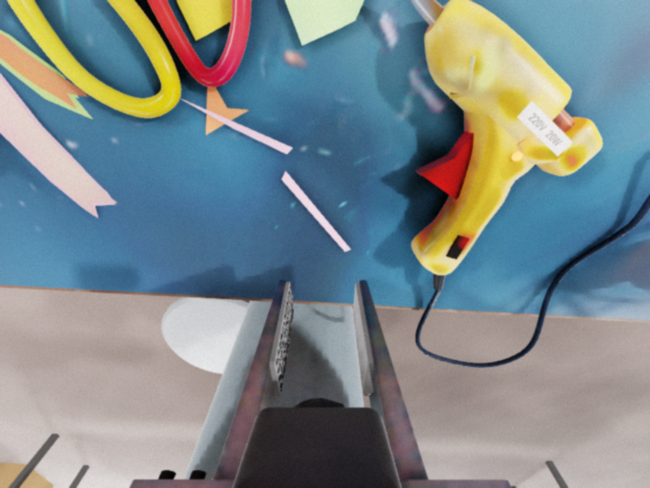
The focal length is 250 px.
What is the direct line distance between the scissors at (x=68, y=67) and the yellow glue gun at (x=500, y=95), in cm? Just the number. 19.8
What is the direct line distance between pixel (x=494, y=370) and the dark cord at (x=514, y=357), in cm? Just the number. 167.0
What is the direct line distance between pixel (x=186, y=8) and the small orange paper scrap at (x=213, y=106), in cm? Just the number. 3.8
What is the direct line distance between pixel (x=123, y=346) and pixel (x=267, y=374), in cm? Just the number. 178.2
